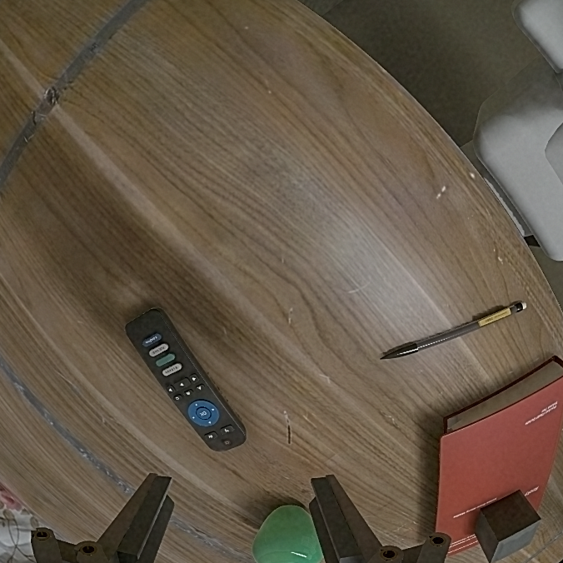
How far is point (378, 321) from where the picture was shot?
0.852 ft

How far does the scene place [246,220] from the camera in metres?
0.245

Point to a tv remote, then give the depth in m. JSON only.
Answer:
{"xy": [183, 367], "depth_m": 0.248}

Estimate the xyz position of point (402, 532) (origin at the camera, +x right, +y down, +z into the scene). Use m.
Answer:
(0.159, 0.315, 0.314)

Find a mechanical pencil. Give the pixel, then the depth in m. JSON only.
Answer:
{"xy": [449, 337], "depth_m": 0.254}

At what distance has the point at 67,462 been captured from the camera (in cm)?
29.8

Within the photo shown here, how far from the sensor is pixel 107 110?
0.226m

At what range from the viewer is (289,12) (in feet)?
0.691

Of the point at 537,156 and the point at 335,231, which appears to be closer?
the point at 335,231

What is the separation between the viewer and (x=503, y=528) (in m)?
0.223

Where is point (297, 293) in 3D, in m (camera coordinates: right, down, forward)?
(0.013, 0.009, 0.255)

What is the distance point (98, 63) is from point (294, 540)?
46.8 centimetres

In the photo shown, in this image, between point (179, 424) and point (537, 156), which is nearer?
point (179, 424)

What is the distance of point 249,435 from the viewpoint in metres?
0.281

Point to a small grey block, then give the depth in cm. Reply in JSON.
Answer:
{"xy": [511, 513], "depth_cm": 23.5}

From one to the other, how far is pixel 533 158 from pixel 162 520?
23.77 inches

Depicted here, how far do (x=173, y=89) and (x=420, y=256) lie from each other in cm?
24.1

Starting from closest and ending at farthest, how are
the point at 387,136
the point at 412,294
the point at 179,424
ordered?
the point at 387,136 → the point at 412,294 → the point at 179,424

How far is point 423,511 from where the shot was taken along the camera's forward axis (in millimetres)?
306

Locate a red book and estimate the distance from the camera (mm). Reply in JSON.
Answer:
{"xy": [530, 420], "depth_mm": 241}

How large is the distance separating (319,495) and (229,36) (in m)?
0.315
